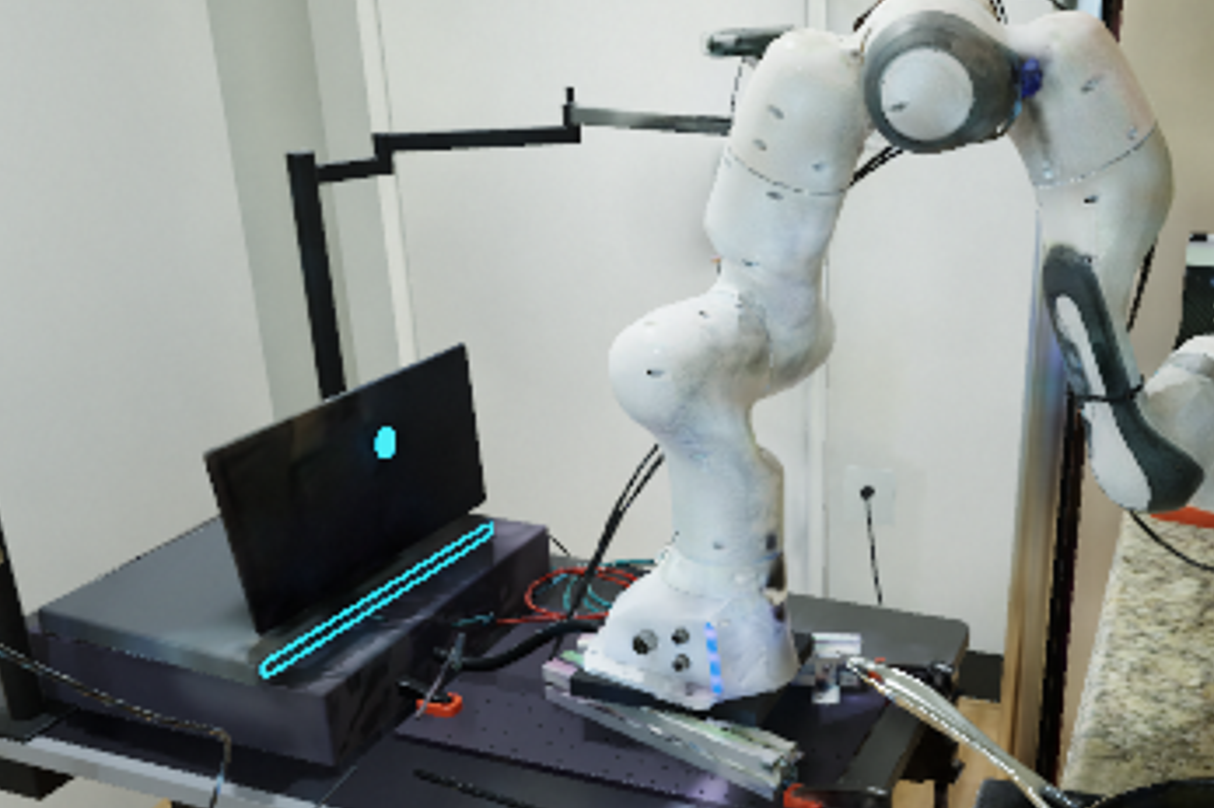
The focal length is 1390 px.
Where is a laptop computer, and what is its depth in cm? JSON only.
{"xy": [351, 487], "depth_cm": 144.0}
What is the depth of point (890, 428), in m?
2.87
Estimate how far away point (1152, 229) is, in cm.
112.2
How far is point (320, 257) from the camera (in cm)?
177.6
